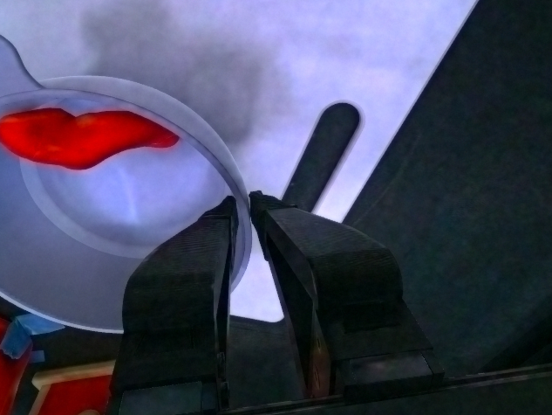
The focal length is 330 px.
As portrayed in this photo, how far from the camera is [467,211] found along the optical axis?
0.223m

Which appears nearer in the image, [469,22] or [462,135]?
[469,22]

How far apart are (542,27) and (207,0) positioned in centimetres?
15.7

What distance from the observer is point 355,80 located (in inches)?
6.15

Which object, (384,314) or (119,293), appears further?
(119,293)

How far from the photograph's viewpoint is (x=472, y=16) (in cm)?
14.8

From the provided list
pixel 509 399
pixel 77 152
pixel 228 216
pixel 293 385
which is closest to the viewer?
pixel 509 399

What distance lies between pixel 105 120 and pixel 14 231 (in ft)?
0.300

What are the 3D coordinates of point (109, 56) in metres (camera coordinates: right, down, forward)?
(-0.076, -0.069, 0.137)

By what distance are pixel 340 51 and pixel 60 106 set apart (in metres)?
0.131

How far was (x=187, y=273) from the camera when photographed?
0.245 ft

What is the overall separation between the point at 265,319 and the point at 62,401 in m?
0.179

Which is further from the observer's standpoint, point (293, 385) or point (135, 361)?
point (293, 385)

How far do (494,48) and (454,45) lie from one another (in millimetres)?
20

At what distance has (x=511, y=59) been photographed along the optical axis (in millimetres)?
163

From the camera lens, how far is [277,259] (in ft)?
0.410

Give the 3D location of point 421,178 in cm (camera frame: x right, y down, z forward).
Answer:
(8.6, -1.9, 20.3)

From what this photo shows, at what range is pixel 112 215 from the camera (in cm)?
18.2

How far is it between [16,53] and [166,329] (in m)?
0.086

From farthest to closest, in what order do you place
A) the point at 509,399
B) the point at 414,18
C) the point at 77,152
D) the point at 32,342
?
the point at 32,342 > the point at 414,18 > the point at 77,152 > the point at 509,399

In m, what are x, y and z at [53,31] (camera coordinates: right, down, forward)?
(-0.097, -0.077, 0.128)

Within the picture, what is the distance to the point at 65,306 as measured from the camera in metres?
0.157

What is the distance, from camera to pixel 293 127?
0.552 ft
